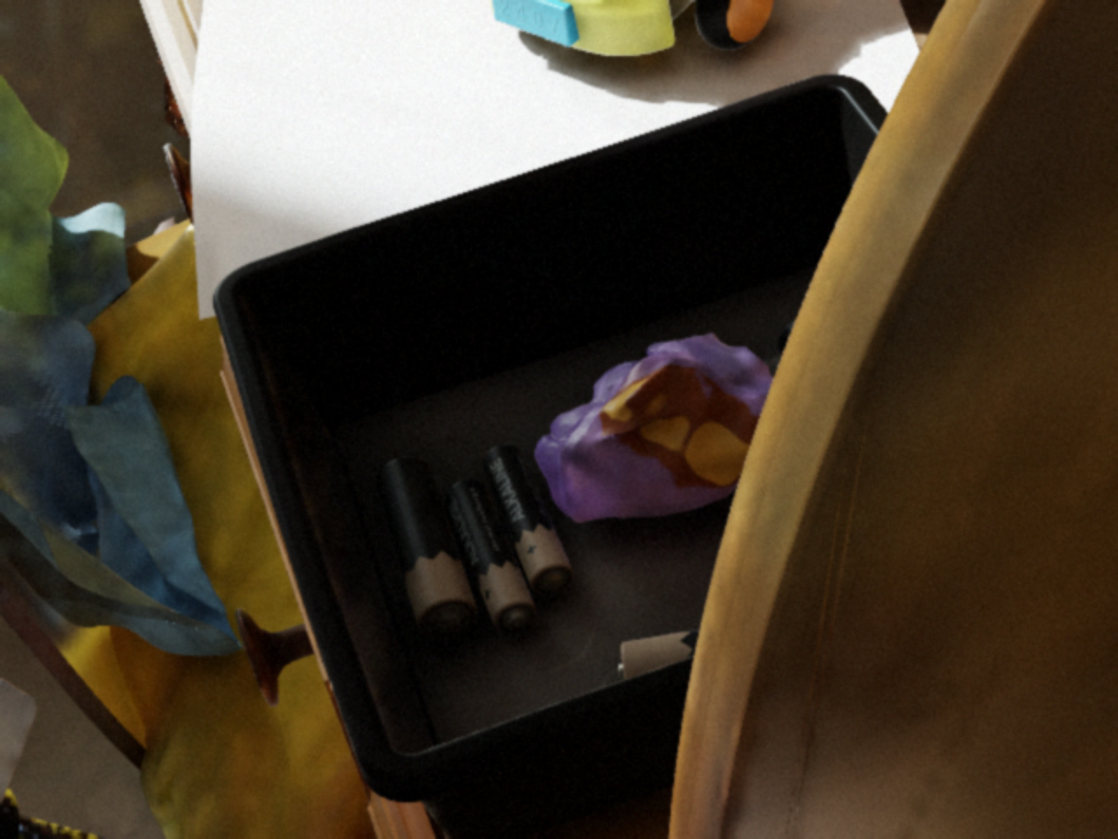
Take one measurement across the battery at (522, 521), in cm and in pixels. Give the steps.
Real size ≈ 1.0 cm
Opposite edges: (506, 528), (546, 511)
Size in the image = √((546 − 506)² + (528 − 511)²) = 43 px
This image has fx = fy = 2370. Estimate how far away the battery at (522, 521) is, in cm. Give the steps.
Distance = focal length × real size / size in the image = 2370 × 1.0 / 43 = 55.1 cm
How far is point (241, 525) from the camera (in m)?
0.959
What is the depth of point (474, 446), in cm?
59.2
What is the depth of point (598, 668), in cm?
53.5
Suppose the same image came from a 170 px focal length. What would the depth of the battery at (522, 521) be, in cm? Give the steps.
Distance = focal length × real size / size in the image = 170 × 1.0 / 43 = 4.0 cm
